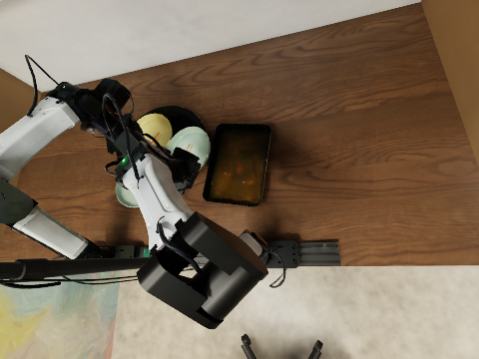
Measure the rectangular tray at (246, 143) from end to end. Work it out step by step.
True span ≈ 26.4 cm
Edges: (231, 204), (242, 123)
Span in the image = sqrt((242 - 231)^2 + (204 - 123)^2) = 82 px
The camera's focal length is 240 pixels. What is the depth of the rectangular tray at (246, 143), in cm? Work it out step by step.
Depth = focal length * true span / span in the image = 240 * 26.4 / 82 = 77.3 cm
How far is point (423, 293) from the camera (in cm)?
115.3
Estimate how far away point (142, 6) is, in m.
0.767
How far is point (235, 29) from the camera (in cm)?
85.3
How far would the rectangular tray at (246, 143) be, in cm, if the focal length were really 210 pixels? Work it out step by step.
Depth = focal length * true span / span in the image = 210 * 26.4 / 82 = 67.6 cm
